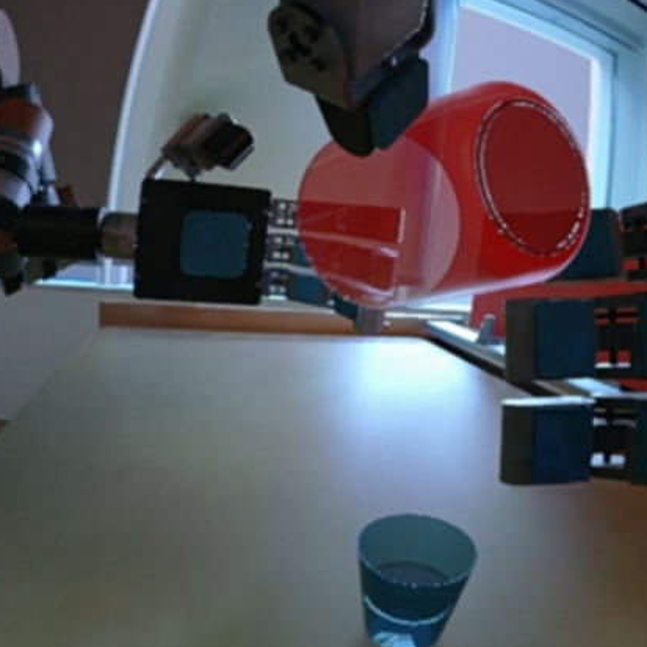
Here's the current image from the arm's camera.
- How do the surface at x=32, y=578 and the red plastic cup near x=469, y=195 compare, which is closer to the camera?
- The red plastic cup near x=469, y=195
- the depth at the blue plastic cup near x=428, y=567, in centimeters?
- 29.1 centimeters
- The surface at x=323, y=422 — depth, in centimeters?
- 66.3 centimeters
